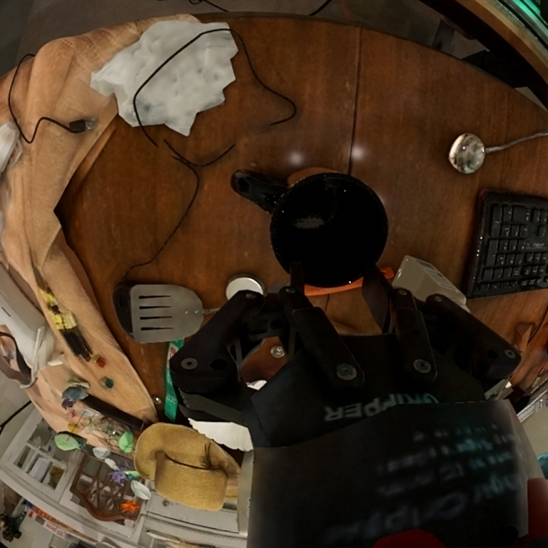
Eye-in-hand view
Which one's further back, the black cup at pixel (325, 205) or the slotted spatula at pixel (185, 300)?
slotted spatula
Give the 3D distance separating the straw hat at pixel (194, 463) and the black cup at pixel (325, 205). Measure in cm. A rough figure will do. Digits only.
47
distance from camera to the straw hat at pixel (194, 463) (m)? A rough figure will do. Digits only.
0.39
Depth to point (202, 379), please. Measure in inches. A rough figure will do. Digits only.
3
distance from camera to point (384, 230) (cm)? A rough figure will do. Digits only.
17
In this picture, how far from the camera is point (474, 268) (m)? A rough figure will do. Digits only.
0.27
